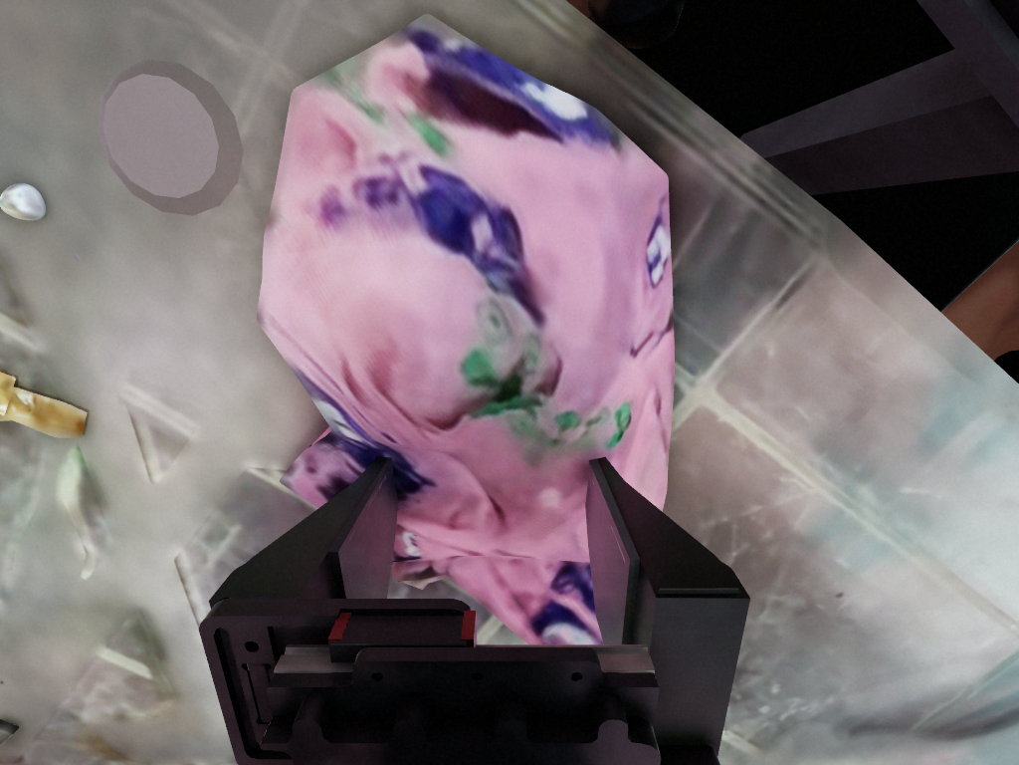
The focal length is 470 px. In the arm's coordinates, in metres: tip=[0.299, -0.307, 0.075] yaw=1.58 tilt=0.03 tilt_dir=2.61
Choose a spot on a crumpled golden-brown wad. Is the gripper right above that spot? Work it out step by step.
Crumpled golden-brown wad: pixel (18, 399)
Spot straight below the gripper: (494, 453)
Offset right in the image ≈ -0.197 m
Offset up in the image ≈ 0.027 m
Image right, in the arm's axes = (cos(yaw), sin(yaw)) = (cos(1.58), sin(1.58)) = (-0.009, 1.000)
Image up, in the arm's axes = (-sin(yaw), cos(yaw)) = (-1.000, -0.009)
Move = offset right · image right + offset up · image up = -0.197 · (-0.009, 1.000) + 0.027 · (-1.000, -0.009) = (-0.025, -0.197) m
Goal = tip + move = (0.299, -0.307) + (-0.025, -0.197) = (0.274, -0.504) m
Distance to move = √((-0.025)² + (-0.197)²) = 0.199 m
Lined up (within 0.02 m)? 0.199 ≥ 0.02, so no
